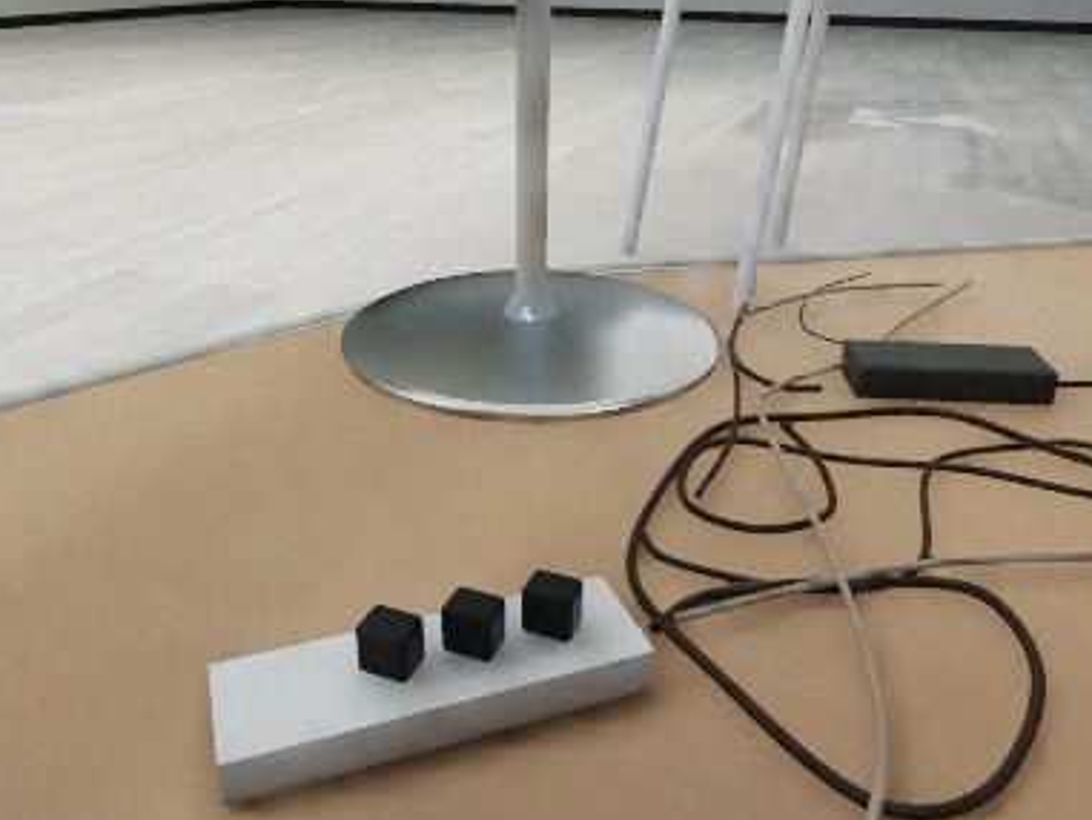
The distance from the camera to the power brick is thirty-three inches.
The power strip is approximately three inches in width.
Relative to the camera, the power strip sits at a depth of twenty inches.
